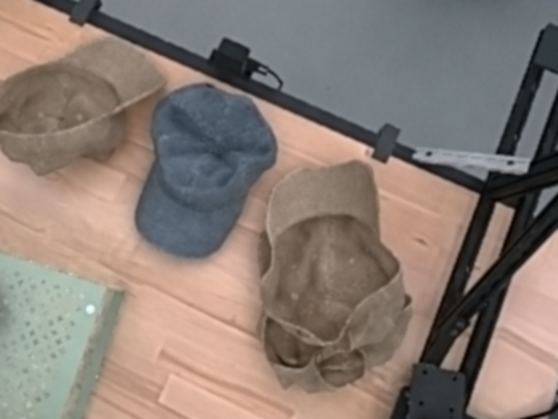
- Quick one: depth of the tan cap near 103,67 in m? Format: JSON
- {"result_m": 0.736}
- How far does the camera sit from point 437,277 in m? Format: JSON
- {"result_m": 0.773}
- In this image, which is closer: point 226,115 or point 338,50? Format: JSON
- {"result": "point 226,115"}
- Compute the depth of point 256,410 in camera coordinates. (Unit: m) Format: JSON
- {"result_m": 0.705}
